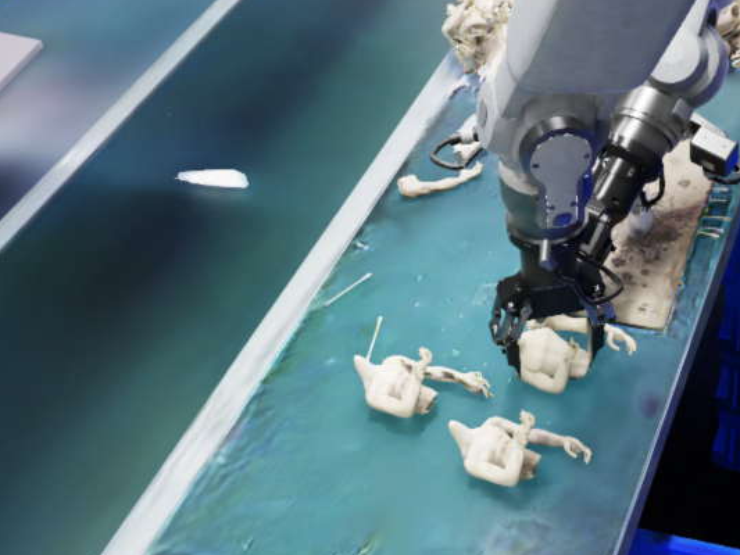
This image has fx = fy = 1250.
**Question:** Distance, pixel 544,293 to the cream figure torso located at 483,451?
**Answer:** 14.9 centimetres

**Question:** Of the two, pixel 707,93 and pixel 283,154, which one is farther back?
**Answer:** pixel 283,154

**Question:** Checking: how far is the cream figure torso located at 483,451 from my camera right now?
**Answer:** 110.3 centimetres

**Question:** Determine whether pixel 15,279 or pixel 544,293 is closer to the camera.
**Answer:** pixel 544,293

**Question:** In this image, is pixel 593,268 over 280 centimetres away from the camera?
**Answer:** no

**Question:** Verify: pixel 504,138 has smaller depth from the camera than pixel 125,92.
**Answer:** yes

